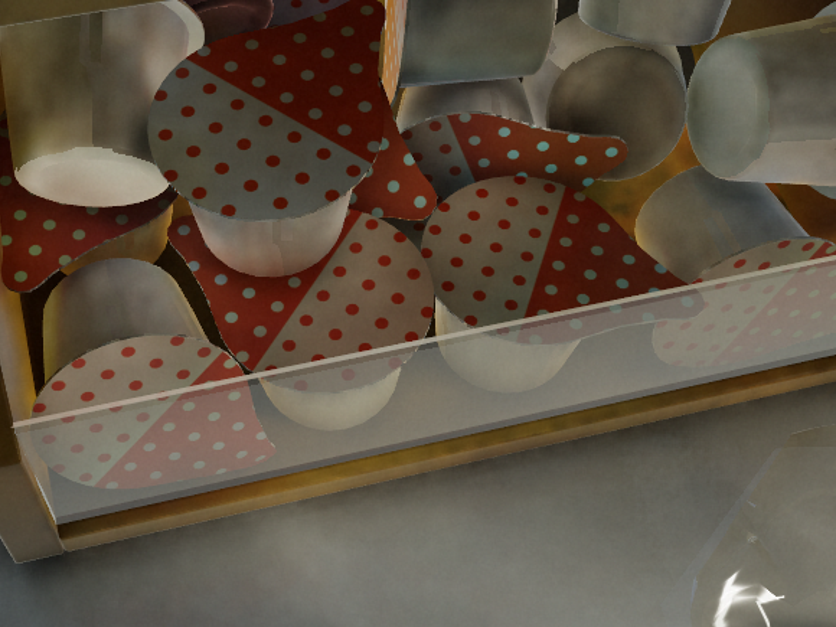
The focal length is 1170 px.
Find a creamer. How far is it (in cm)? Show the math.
Location: (237, 133)
Edge pixels: (253, 31), (321, 258)
Size in the image = √((321 - 253)² + (258 - 31)²) = 237 px
Physical size ≈ 3.7 cm
Depth = focal length × physical size / size in the image = 1170 × 3.7 / 237 = 18.3 cm
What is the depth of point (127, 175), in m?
0.182
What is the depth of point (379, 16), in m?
0.182
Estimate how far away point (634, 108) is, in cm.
20.3
